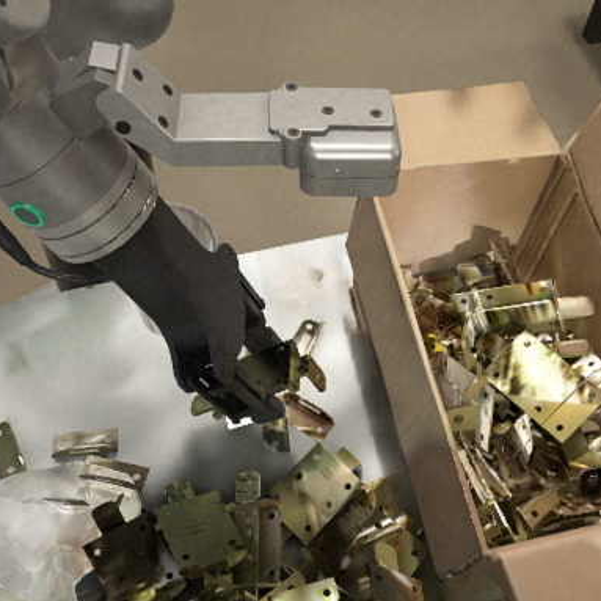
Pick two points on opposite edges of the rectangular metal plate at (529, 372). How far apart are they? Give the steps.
Physical span ≈ 4.0 cm
Edges: (515, 403), (554, 353)
Apparent span = sqrt((554 - 515)^2 + (403 - 353)^2) = 63 px
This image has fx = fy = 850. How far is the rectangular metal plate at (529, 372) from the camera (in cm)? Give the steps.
Depth = focal length * physical span / apparent span = 850 * 4.0 / 63 = 54.0 cm
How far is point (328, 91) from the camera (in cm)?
35.6
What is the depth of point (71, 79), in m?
0.325
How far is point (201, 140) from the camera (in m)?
0.337
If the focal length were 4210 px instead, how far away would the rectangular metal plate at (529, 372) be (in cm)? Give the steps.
Depth = focal length * physical span / apparent span = 4210 * 4.0 / 63 = 267.3 cm
